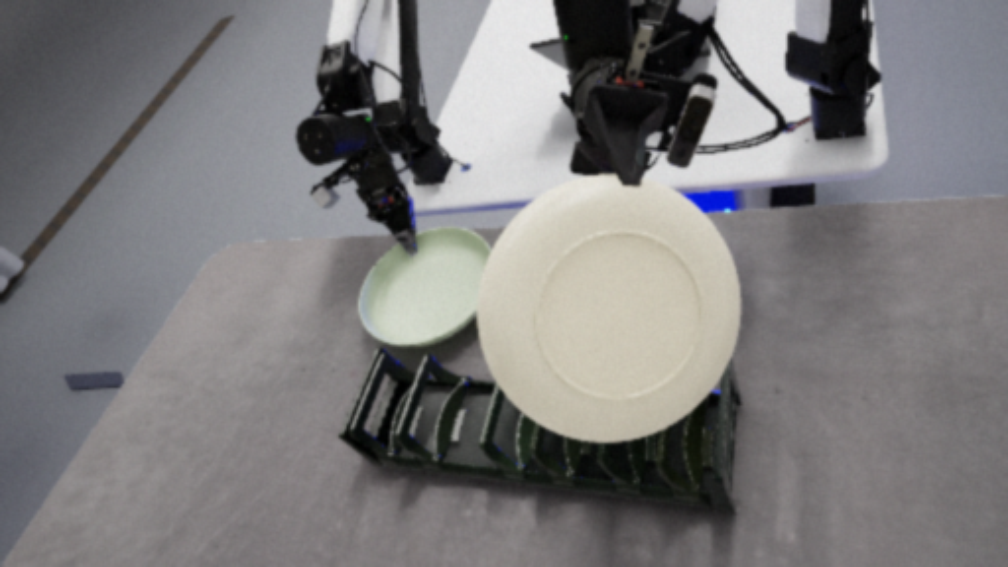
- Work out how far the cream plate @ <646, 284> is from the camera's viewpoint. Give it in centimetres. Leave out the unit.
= 45.5
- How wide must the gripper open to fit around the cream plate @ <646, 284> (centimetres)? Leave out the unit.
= 18.6
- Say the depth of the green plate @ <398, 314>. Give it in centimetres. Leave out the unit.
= 87.7
